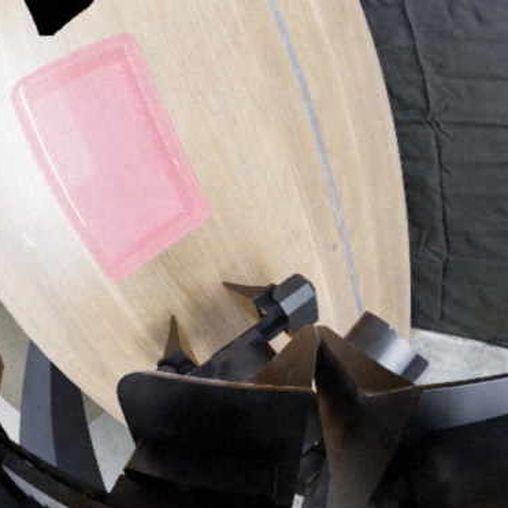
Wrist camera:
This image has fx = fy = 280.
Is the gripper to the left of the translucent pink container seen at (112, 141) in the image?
No.
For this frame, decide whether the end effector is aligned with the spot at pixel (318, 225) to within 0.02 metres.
No.
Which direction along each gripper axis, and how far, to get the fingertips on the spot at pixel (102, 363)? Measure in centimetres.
Left by 22.5 centimetres, then down by 12.5 centimetres, then forward by 12.1 centimetres.
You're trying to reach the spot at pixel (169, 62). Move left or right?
Left.
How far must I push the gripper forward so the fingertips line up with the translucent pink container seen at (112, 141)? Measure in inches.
Approx. 3.9 inches.
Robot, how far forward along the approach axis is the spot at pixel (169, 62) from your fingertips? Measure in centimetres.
Approx. 17.9 centimetres.
